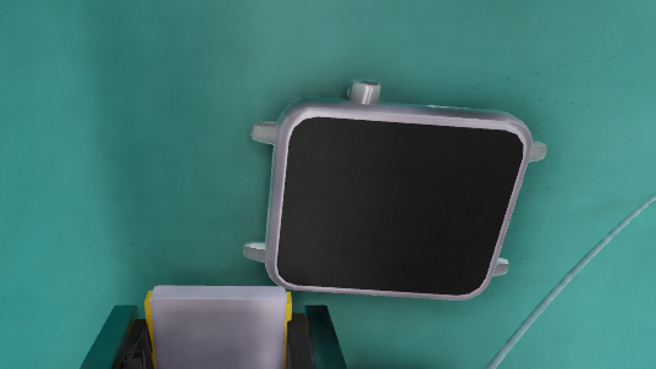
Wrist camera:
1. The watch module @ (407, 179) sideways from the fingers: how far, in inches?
1.4 inches to the right
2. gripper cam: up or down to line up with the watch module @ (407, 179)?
up
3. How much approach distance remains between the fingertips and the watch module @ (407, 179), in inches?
0.8 inches
